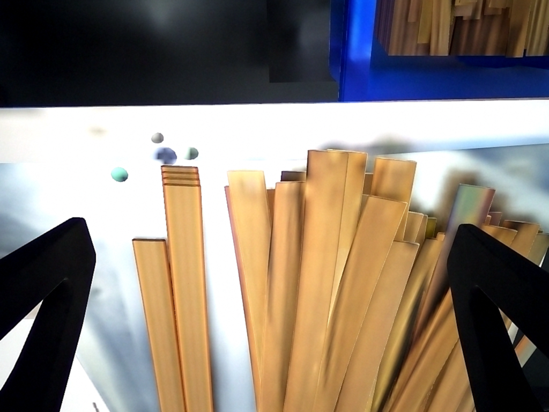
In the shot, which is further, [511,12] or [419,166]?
[511,12]

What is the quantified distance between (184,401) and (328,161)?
210 millimetres

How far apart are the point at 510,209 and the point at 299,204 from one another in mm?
108

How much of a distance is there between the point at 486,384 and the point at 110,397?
11.50 inches

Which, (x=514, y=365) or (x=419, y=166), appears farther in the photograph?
(x=419, y=166)

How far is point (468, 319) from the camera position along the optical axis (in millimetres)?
109

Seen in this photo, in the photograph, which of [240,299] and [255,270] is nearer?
[255,270]

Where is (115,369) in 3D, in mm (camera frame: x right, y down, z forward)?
(-103, 106, 314)

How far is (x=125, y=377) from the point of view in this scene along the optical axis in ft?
1.04

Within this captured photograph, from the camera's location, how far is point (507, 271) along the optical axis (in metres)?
0.09

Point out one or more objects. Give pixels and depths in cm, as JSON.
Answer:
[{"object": "loose brown stick", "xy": [443, 29], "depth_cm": 48.7}, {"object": "light brown stick", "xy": [356, 192], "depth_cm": 21.8}]

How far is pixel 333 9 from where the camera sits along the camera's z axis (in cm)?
60.2

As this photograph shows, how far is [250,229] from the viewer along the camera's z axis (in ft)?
0.80

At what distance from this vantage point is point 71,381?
0.32 m

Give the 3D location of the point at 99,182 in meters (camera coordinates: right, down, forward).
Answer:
(-0.086, -0.012, 0.238)

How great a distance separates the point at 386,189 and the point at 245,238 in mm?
75

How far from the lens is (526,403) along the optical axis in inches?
3.85

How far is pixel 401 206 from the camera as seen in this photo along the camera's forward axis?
0.706ft
